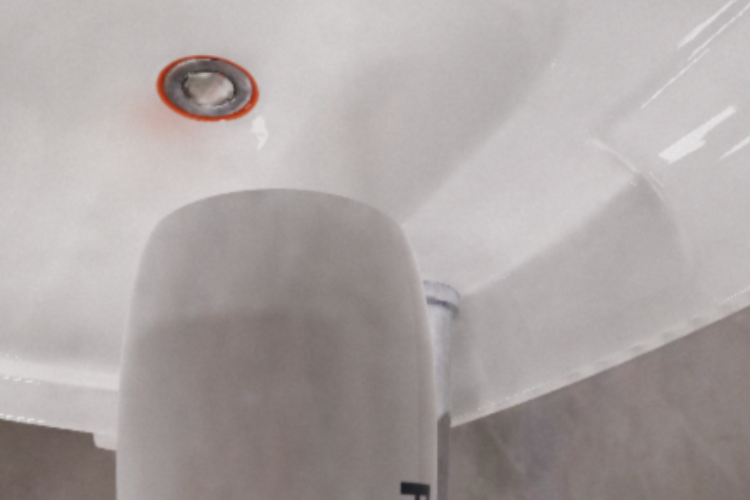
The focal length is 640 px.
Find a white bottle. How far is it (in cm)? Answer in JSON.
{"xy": [273, 296], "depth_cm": 6.9}
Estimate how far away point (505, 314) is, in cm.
37.8
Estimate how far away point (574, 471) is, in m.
0.350
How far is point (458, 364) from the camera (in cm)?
42.3
